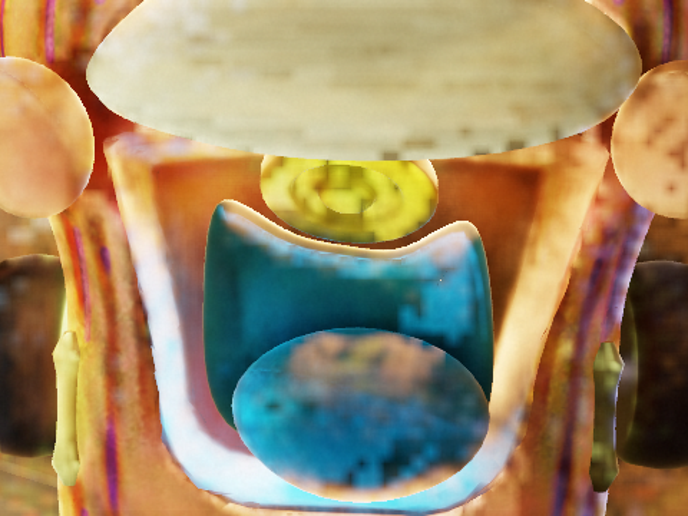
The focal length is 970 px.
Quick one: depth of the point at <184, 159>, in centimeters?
roughly 11.7cm
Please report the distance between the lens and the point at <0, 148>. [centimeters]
roughly 8.6cm
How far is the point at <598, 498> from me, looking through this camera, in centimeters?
roughly 10.5cm
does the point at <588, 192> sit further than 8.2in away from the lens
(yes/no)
no
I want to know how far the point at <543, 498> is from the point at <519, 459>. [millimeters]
roughly 5mm
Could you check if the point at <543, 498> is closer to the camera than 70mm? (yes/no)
no
